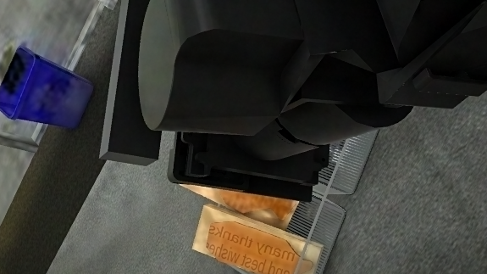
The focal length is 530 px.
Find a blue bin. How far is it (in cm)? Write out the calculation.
Location: (50, 82)
Edge pixels: (4, 76), (83, 112)
Size in the image = √((83 − 4)² + (112 − 76)²) = 87 px
True size ≈ 36.2 cm
Depth = focal length × true size / size in the image = 530 × 36.2 / 87 = 220.5 cm
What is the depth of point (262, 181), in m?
0.349
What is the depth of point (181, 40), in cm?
18.6
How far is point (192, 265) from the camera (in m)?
0.692
